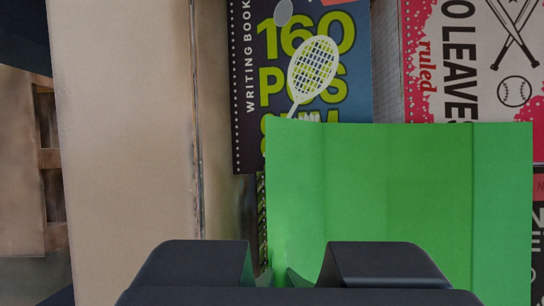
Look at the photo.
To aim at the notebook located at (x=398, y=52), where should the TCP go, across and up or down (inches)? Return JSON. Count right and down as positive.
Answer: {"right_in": 4.7, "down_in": -5.3}
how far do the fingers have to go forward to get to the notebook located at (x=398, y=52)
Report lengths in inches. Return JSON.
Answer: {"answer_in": 5.6}
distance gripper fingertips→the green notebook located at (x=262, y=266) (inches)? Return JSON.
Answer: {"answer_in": 4.0}
